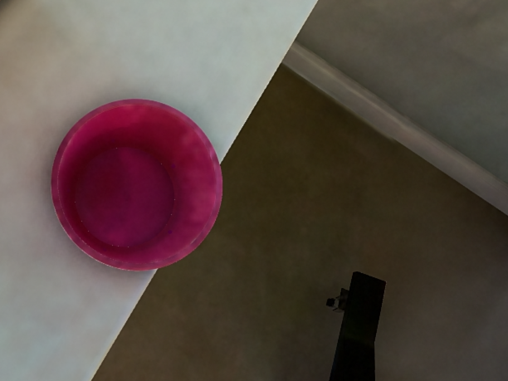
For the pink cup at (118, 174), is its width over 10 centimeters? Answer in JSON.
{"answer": false}
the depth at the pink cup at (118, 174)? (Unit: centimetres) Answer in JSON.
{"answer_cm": 23.9}
